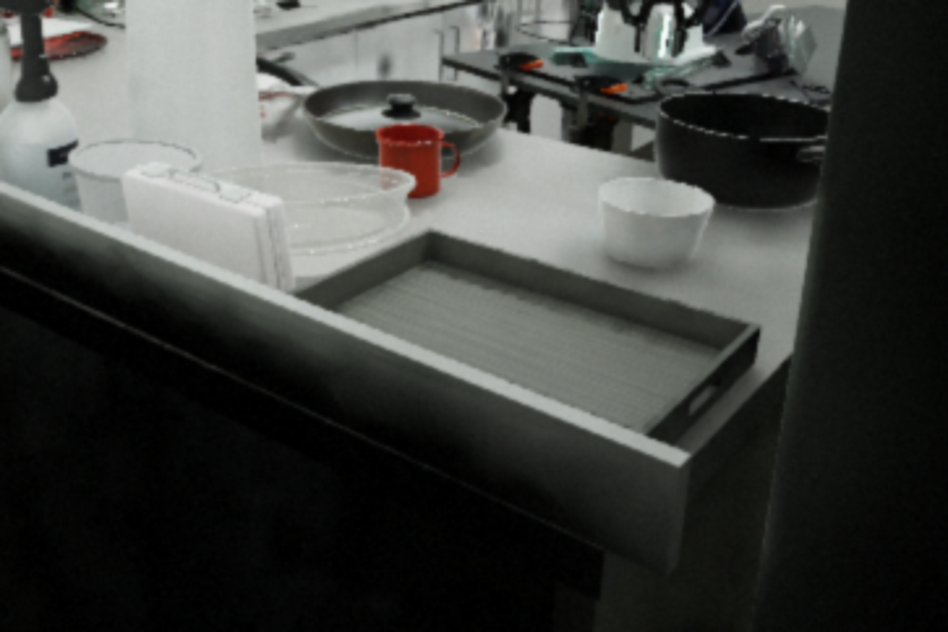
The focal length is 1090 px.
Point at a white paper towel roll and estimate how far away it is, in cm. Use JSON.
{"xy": [207, 58], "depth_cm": 129.2}
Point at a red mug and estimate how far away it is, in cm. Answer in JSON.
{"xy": [416, 147], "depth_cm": 138.3}
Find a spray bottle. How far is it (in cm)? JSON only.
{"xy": [24, 134], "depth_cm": 117.7}
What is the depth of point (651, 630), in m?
0.90
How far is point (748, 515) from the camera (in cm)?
107.1
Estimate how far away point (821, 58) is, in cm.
212.8
